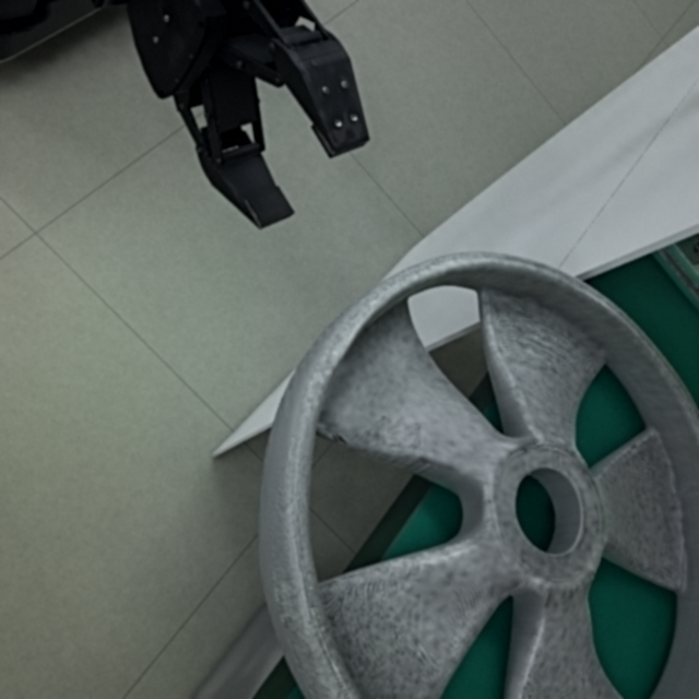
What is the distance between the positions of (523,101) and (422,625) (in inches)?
65.66

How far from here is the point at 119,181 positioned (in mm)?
1234

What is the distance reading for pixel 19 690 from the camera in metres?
0.99

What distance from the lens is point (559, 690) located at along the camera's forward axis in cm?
37.1

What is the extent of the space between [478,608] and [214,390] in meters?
0.93

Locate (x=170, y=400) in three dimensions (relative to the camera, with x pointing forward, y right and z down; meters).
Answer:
(1.186, -0.295, 0.084)

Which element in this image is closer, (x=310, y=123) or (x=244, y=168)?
(x=244, y=168)

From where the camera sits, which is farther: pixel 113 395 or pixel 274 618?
pixel 113 395

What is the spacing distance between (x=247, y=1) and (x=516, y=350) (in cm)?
23.7

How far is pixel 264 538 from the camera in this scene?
12.39 inches

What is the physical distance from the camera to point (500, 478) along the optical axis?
0.36m

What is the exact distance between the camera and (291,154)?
141.5cm

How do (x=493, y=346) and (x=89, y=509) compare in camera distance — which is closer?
(x=493, y=346)

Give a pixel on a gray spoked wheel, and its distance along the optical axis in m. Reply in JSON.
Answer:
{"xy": [569, 328], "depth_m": 0.447}

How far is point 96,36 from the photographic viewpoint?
127.8cm

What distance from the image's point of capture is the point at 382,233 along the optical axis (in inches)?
58.10

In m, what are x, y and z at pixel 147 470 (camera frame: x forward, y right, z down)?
(1.142, -0.321, 0.192)

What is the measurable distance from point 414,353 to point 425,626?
0.14 metres
